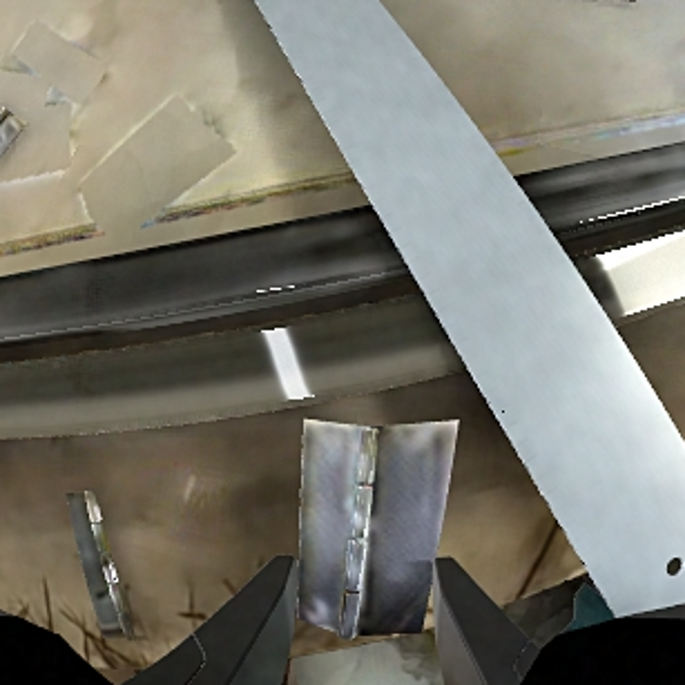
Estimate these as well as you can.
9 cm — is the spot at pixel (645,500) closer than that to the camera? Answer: nope
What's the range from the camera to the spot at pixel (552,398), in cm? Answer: 13.0 cm from the camera.
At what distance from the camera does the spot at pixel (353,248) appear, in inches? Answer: About 5.9 in from the camera.
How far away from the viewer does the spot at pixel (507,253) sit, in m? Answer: Close to 0.138 m.
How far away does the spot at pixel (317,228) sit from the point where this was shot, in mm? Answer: 154 mm, roughly.
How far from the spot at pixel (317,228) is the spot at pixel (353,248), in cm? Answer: Approximately 1.2 cm.
